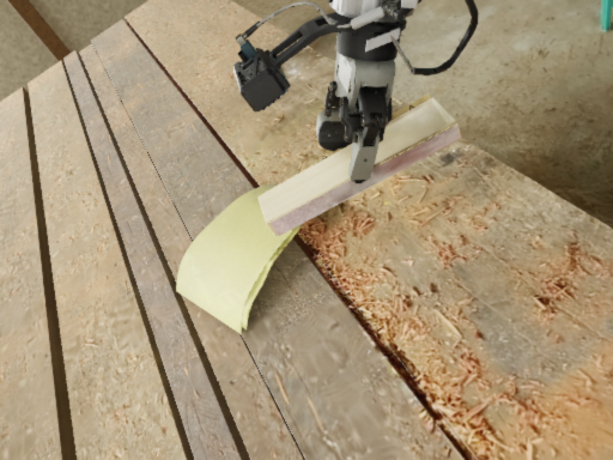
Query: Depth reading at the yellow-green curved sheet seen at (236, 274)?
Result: 66.4 cm or so.
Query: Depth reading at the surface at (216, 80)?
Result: 112.3 cm or so.
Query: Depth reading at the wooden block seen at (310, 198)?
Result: 56.3 cm or so.
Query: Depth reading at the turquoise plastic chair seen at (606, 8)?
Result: 177.8 cm or so.
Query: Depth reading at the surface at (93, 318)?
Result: 78.0 cm or so.
